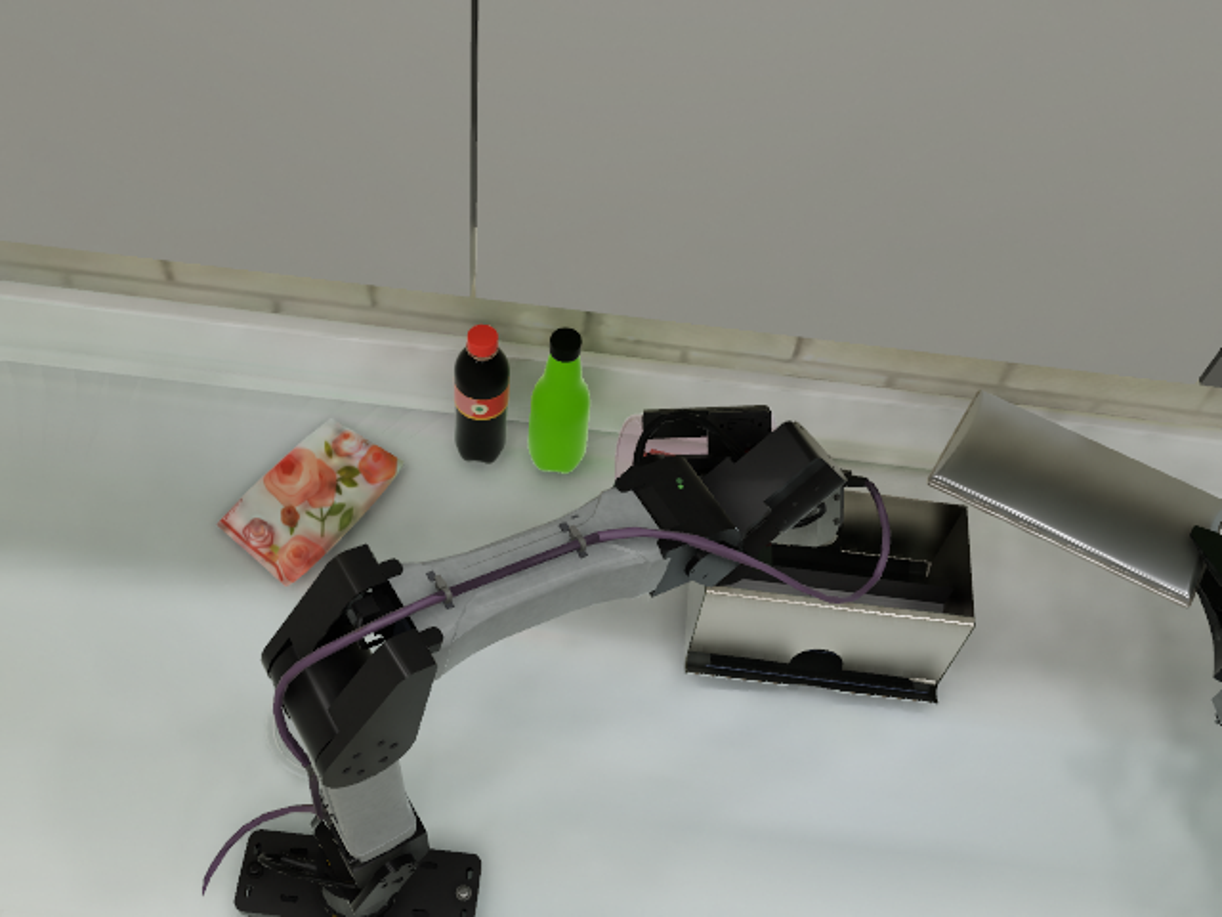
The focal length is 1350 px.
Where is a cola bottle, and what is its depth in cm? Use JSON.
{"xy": [478, 392], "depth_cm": 130.1}
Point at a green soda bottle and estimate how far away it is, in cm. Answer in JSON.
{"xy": [560, 404], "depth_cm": 131.1}
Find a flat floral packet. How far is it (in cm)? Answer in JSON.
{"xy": [287, 524], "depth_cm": 132.9}
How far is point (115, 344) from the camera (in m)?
1.410
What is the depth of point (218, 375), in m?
1.438
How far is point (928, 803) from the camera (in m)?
1.249
